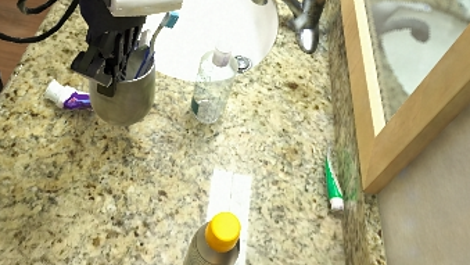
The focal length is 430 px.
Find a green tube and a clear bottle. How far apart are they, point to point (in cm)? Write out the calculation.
Green tube: at (332, 181), depth: about 67.3 cm
Clear bottle: at (210, 78), depth: about 62.8 cm
Gap in the image plane: about 24.5 cm
Depth gap = 67.3 - 62.8 = 4.5 cm
Distance = sqrt(gap in the image plane^2 + depth gap^2) = sqrt(24.5^2 + 4.5^2) = 24.9 cm
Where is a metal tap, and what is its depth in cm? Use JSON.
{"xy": [309, 27], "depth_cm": 90.0}
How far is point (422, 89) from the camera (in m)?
0.508
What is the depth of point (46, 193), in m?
0.587
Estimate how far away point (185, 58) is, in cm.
99.3
